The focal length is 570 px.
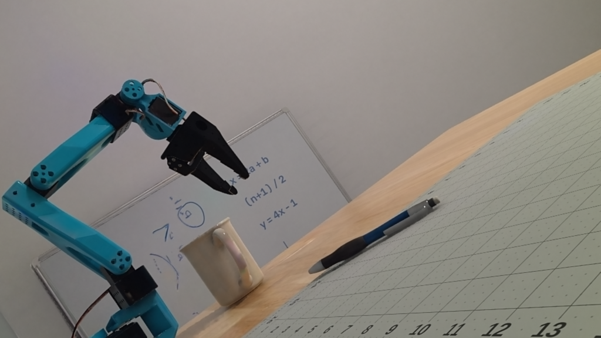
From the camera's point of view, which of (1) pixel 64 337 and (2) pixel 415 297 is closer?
(2) pixel 415 297

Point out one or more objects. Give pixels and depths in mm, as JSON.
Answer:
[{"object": "blue writing utensil", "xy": [342, 253], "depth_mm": 505}, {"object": "white mug", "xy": [237, 264], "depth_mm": 698}]

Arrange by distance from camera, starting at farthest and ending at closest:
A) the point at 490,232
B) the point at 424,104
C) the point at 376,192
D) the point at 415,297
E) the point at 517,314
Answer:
the point at 424,104 → the point at 376,192 → the point at 490,232 → the point at 415,297 → the point at 517,314

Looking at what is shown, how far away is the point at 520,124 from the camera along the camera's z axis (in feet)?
1.987

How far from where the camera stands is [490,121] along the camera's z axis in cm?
81.2

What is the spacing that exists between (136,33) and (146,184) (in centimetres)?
48.7

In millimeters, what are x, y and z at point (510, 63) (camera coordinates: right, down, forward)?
(850, -428, 2314)

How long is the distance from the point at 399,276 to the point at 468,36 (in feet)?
6.876

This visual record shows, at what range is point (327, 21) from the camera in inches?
80.93

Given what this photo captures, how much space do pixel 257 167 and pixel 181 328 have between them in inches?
39.49

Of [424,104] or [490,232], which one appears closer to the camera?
[490,232]

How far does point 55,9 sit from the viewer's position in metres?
1.727

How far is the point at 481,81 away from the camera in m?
2.237

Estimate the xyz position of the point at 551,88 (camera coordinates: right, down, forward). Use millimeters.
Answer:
(323, -104, 735)

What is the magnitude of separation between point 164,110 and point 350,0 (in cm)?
160.0

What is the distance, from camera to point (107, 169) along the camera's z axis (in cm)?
166.5

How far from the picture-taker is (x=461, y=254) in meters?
0.317

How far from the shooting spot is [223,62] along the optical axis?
6.153 ft
